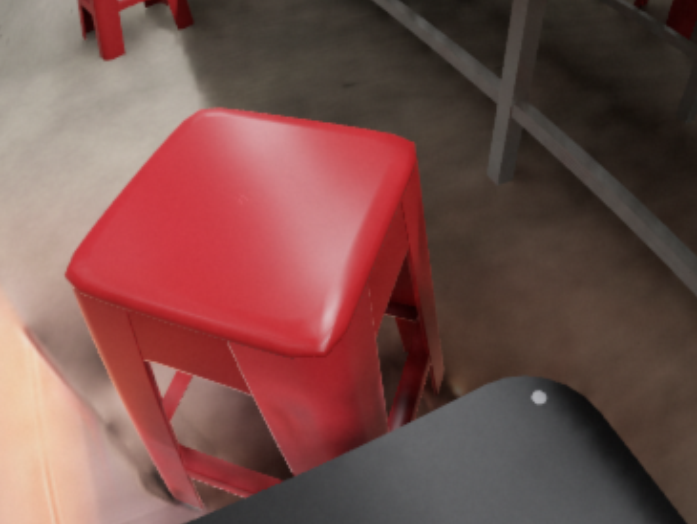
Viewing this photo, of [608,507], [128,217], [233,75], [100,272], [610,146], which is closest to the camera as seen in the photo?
[608,507]

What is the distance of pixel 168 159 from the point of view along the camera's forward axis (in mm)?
519

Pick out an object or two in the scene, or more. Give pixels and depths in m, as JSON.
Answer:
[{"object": "stool", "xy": [220, 255], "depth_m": 0.434}]

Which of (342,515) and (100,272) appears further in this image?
(100,272)

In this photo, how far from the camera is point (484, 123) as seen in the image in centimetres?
129.0

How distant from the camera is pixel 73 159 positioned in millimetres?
1301

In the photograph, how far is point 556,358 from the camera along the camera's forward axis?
859mm

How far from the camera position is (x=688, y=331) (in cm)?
86.7

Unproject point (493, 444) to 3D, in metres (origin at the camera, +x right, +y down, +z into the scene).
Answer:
(0.105, 0.137, 0.395)

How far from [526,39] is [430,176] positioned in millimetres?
372

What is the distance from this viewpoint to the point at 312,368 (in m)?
0.388

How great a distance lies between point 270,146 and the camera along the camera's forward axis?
521mm

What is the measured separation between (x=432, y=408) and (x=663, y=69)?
4.418 feet

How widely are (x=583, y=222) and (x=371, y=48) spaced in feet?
2.770

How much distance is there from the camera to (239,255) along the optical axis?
43.2cm

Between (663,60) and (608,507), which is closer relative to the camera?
(608,507)

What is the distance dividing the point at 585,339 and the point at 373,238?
23.53 inches

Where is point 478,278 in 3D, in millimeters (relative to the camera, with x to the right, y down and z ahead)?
(230, 29, 980)
